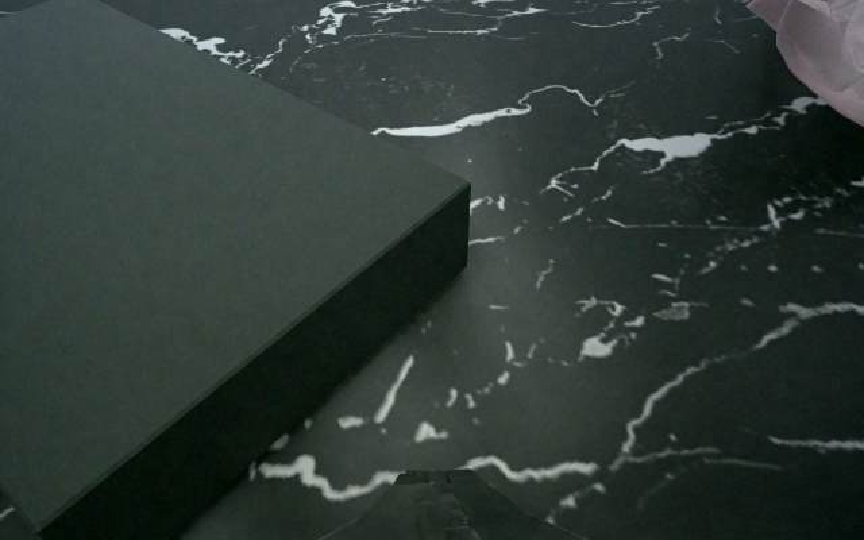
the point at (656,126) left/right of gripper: right
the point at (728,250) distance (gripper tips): 10.2 centimetres
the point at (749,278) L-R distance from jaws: right 7.5 centimetres
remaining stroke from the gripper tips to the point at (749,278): 6.1 centimetres
